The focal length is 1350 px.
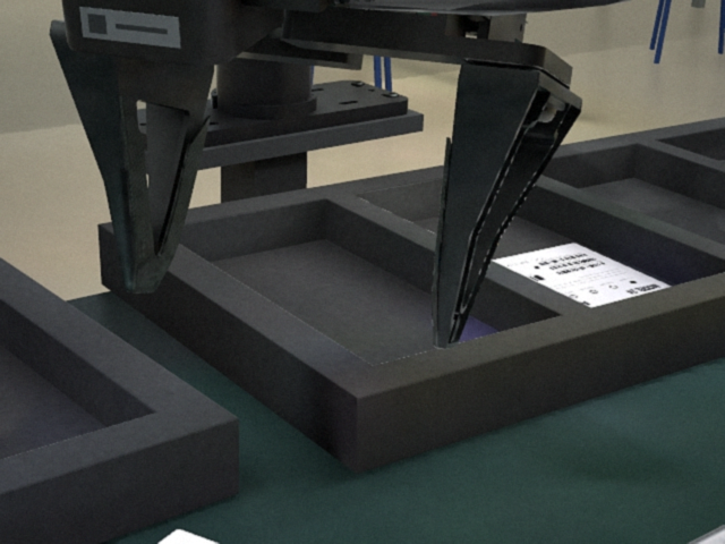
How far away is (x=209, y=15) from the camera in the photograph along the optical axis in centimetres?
29.5

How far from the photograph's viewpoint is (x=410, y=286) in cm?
65.2

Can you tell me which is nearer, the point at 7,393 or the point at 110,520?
the point at 110,520

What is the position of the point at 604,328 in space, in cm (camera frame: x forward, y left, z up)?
(55.5, -10.0, -2.3)

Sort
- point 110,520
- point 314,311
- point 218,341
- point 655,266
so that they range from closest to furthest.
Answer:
point 110,520 → point 218,341 → point 314,311 → point 655,266

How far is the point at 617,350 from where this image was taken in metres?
0.56

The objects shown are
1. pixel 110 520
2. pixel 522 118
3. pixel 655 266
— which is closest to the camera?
pixel 522 118

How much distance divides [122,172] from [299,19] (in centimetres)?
7.3

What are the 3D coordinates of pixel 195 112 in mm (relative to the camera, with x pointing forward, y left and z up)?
(423, 53, 50)

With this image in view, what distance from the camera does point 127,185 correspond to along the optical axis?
0.39 m

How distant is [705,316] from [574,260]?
10.8 centimetres

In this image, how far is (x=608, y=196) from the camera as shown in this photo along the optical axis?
0.80m

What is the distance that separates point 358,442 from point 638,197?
14.24 inches

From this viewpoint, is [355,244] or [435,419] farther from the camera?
[355,244]

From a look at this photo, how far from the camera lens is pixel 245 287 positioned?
1.910 ft

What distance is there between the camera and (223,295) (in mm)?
573

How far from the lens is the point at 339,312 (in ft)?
2.03

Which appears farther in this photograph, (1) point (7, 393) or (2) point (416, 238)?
(2) point (416, 238)

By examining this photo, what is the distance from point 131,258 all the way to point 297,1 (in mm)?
125

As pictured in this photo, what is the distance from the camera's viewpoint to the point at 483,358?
1.714ft

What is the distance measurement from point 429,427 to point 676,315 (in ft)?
0.44

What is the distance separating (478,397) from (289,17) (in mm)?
215

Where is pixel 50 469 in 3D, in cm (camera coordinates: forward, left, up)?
(43.2, 10.0, -6.3)
